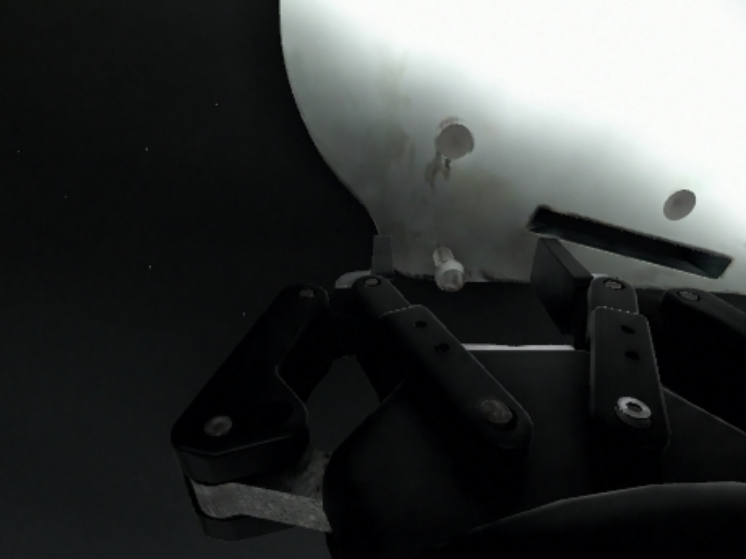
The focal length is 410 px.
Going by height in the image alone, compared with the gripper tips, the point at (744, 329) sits lower.
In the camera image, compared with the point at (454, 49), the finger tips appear lower.
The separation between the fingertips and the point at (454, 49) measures 75 millimetres.
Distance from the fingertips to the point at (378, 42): 83 millimetres.
